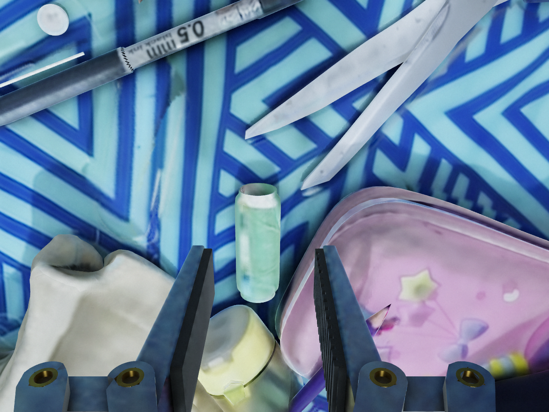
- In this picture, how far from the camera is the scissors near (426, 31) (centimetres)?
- 21.1 cm.
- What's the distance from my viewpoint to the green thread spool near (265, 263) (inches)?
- 8.9 in.
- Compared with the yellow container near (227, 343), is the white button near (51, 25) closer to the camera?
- Yes.
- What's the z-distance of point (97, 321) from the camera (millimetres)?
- 208 mm.
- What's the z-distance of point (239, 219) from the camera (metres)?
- 0.221 m.
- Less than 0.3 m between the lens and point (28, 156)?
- Yes.
